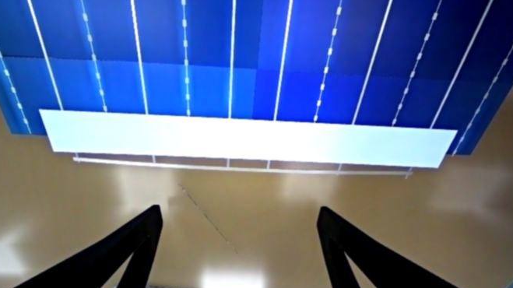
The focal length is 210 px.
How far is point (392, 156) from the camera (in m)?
0.101
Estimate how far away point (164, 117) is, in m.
0.091
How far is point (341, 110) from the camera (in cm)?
9.2
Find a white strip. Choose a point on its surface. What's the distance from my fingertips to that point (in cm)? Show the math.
Where the fingertips would meet: pixel (240, 214), depth ≈ 11.1 cm
White strip: pixel (409, 152), depth ≈ 10.1 cm
Ahead = object depth - fingertip depth = 10.1 - 11.1 = -1.0 cm
Right of the fingertips ≈ 8.1 cm
Down from the fingertips ≈ -3.4 cm
Distance = sqrt(ahead^2 + right^2 + down^2) = sqrt((-1.0)^2 + 8.1^2 + (-3.4)^2) = 8.8 cm
